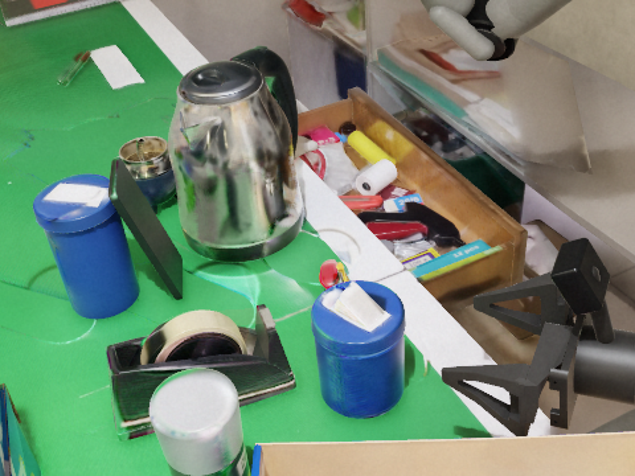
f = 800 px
Estimate depth: point (119, 423). [inches]
Answer:
About 29.8 inches.
Between the short blue canister at (367, 385) and the yellow cylinder at (356, 143), what's closest to the camera?
Answer:
The short blue canister.
Say how far the steel electric kettle at (244, 204) is from the tall blue canister at (103, 294). [inches]
Answer:
About 7.4 inches.
distance camera the steel electric kettle at (244, 204)
[inches]
Answer:
About 36.5 inches.
Say which is nearer to the lens: point (226, 230) or point (254, 384).
Answer:
Point (254, 384).
please estimate depth for the tall blue canister at (103, 294)
[inches]
Answer:
About 35.0 inches.
camera distance: point (66, 217) less than point (561, 146)? Write 1 for yes and 0 for no.
Answer:
1
If I'm looking through this camera, how far away is point (603, 320)? [inches]
Answer:
About 24.1 inches.
